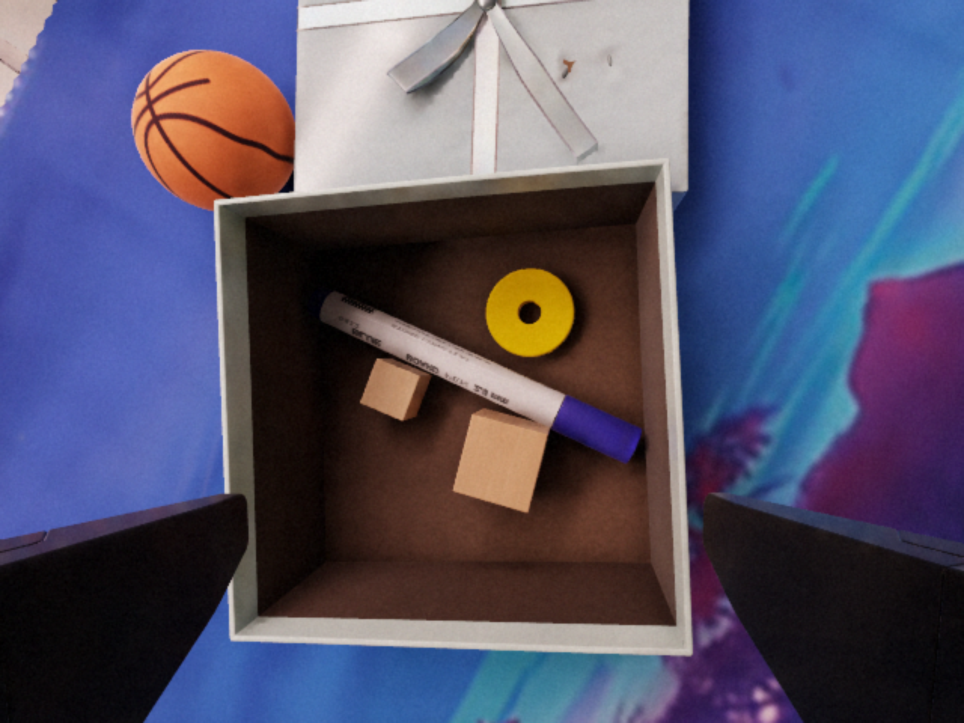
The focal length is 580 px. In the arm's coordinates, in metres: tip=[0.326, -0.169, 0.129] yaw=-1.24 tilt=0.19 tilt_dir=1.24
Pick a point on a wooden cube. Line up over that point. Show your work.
Wooden cube: pixel (398, 381)
Going straight down, the gripper lands at: (521, 446)
Error right in the picture ≈ -0.050 m
Error up in the picture ≈ 0.023 m
Picture right, in the arm's axes = (cos(yaw), sin(yaw)) = (cos(-1.24), sin(-1.24)) = (0.325, -0.946)
Picture up, in the arm's axes = (-sin(yaw), cos(yaw)) = (0.946, 0.325)
Move = error right × picture right + error up × picture up = -0.050 × (0.325, -0.946) + 0.023 × (0.946, 0.325) = (0.006, 0.055) m
New position = tip + move = (0.326, -0.169) + (0.006, 0.055) = (0.332, -0.114) m
Length of the move = √(0.006² + 0.055²) = 0.055 m
Lined up already (within 0.02 m)? 0.055 ≥ 0.02, so no
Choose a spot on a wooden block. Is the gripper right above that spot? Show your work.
Wooden block: pixel (508, 482)
Going straight down, the gripper lands at: (521, 446)
Error right in the picture ≈ -0.005 m
Error up in the picture ≈ -0.014 m
Picture right, in the arm's axes = (cos(yaw), sin(yaw)) = (cos(-1.24), sin(-1.24)) = (0.325, -0.946)
Picture up, in the arm's axes = (-sin(yaw), cos(yaw)) = (0.946, 0.325)
Move = error right × picture right + error up × picture up = -0.005 × (0.325, -0.946) + (-0.014) × (0.946, 0.325) = (-0.015, 0.000) m
New position = tip + move = (0.326, -0.169) + (-0.015, 0.000) = (0.311, -0.169) m
Length of the move = √((-0.015)² + 0.000²) = 0.015 m
Lined up (within 0.02 m)? 0.015 < 0.02, so yes
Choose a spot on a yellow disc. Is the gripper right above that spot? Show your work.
Yellow disc: pixel (505, 295)
Going straight down, the gripper lands at: (521, 446)
Error right in the picture ≈ -0.009 m
Error up in the picture ≈ 0.058 m
Picture right, in the arm's axes = (cos(yaw), sin(yaw)) = (cos(-1.24), sin(-1.24)) = (0.325, -0.946)
Picture up, in the arm's axes = (-sin(yaw), cos(yaw)) = (0.946, 0.325)
Move = error right × picture right + error up × picture up = -0.009 × (0.325, -0.946) + 0.058 × (0.946, 0.325) = (0.052, 0.027) m
New position = tip + move = (0.326, -0.169) + (0.052, 0.027) = (0.378, -0.142) m
Length of the move = √(0.052² + 0.027²) = 0.059 m
Lined up (within 0.02 m)? 0.059 ≥ 0.02, so no
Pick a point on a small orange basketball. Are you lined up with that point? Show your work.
Small orange basketball: pixel (207, 131)
Going straight down, the gripper lands at: (521, 446)
Error right in the picture ≈ -0.110 m
Error up in the picture ≈ 0.113 m
Picture right, in the arm's axes = (cos(yaw), sin(yaw)) = (cos(-1.24), sin(-1.24)) = (0.325, -0.946)
Picture up, in the arm's axes = (-sin(yaw), cos(yaw)) = (0.946, 0.325)
Move = error right × picture right + error up × picture up = -0.110 × (0.325, -0.946) + 0.113 × (0.946, 0.325) = (0.071, 0.141) m
New position = tip + move = (0.326, -0.169) + (0.071, 0.141) = (0.397, -0.028) m
Length of the move = √(0.071² + 0.141²) = 0.158 m
Lined up (within 0.02 m)? 0.158 ≥ 0.02, so no
